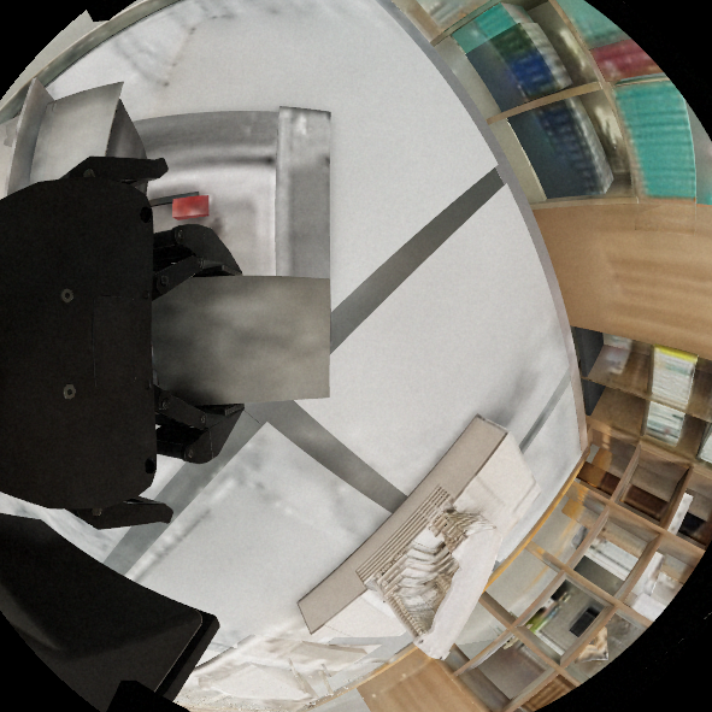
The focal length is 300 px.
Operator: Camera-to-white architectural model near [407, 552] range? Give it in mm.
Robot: approx. 451 millimetres
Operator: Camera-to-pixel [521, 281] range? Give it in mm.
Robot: approx. 542 millimetres
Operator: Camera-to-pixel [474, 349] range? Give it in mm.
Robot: approx. 518 millimetres
